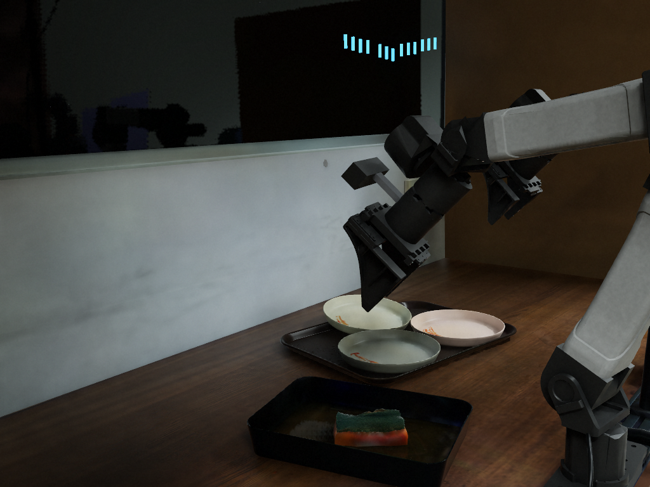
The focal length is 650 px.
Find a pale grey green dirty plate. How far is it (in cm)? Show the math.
Position in the image: (400, 359)
Opposite edges: (339, 351), (439, 351)
Size in the image = 439 - 339 = 100 px
Actual size: about 18.1 cm
Depth = focal length * actual size / size in the image = 650 * 18.1 / 100 = 117.7 cm
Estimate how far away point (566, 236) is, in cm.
175.7
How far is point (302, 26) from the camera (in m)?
1.456
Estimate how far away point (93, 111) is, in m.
1.084
